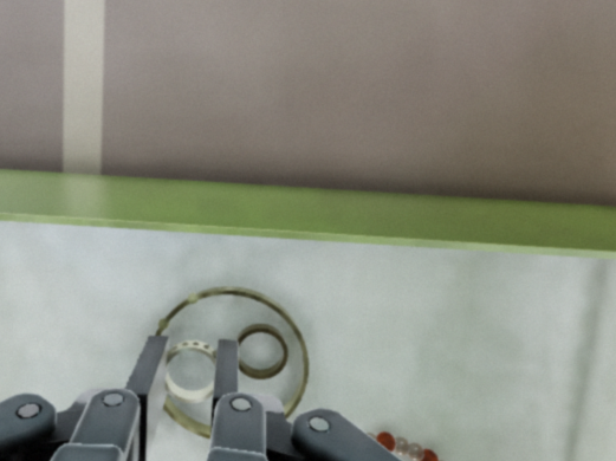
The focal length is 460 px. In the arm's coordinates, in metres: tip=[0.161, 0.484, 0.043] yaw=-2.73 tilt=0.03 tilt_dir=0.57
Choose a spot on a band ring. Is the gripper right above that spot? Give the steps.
Band ring: at (257, 326)
Where the gripper would land: (198, 342)
Gap right in the image ≈ 0.021 m
Gap up in the image ≈ 0.009 m
Image right, in the arm's axes = (cos(yaw), sin(yaw)) = (cos(-2.73), sin(-2.73)) = (-0.916, -0.400)
Image up, in the arm's axes = (-sin(yaw), cos(yaw)) = (0.400, -0.916)
Move = gap right × image right + gap up × image up = 0.021 × (-0.916, -0.400) + 0.009 × (0.400, -0.916) = (-0.016, -0.017) m
New position = tip + move = (0.161, 0.484) + (-0.016, -0.017) = (0.145, 0.467) m
Distance to move = √((-0.016)² + (-0.017)²) = 0.023 m
Lined up (within 0.02 m)? 0.023 ≥ 0.02, so no
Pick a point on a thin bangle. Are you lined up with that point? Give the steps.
Thin bangle: at (287, 411)
Where the gripper would land: (198, 342)
Gap right in the image ≈ 0.035 m
Gap up in the image ≈ -0.022 m
Image right, in the arm's axes = (cos(yaw), sin(yaw)) = (cos(-2.73), sin(-2.73)) = (-0.916, -0.400)
Image up, in the arm's axes = (-sin(yaw), cos(yaw)) = (0.400, -0.916)
Move = gap right × image right + gap up × image up = 0.035 × (-0.916, -0.400) + (-0.022) × (0.400, -0.916) = (-0.041, 0.006) m
New position = tip + move = (0.161, 0.484) + (-0.041, 0.006) = (0.120, 0.490) m
Distance to move = √((-0.041)² + 0.006²) = 0.041 m
Lined up (within 0.02 m)? 0.041 ≥ 0.02, so no
